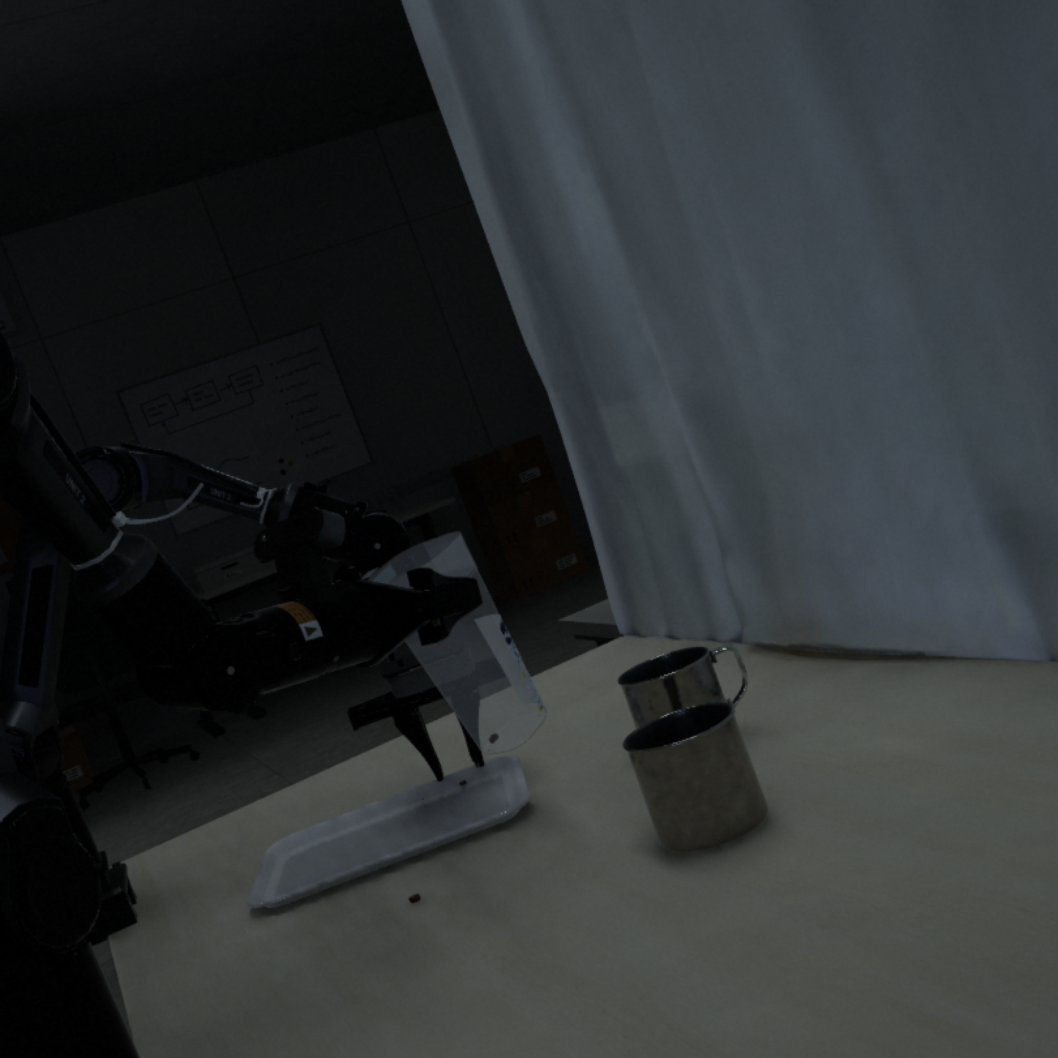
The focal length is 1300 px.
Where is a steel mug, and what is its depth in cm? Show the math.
Location: (693, 796)
Endpoints: (643, 797), (751, 760)
Size in pixels = sqrt((751 - 643)**2 + (797 - 760)**2) = 114 px
Real size ~ 7.8 cm
Depth = focal length * real size / size in pixels = 1300 * 7.8 / 114 = 88.9 cm
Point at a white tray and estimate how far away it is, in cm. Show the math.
Location: (359, 830)
Endpoints: (253, 882), (525, 779)
Size in pixels = sqrt((525 - 253)**2 + (882 - 779)**2) = 291 px
Real size ~ 26.1 cm
Depth = focal length * real size / size in pixels = 1300 * 26.1 / 291 = 116.6 cm
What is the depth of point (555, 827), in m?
1.04
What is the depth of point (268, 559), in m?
0.96
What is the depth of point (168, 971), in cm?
104.9
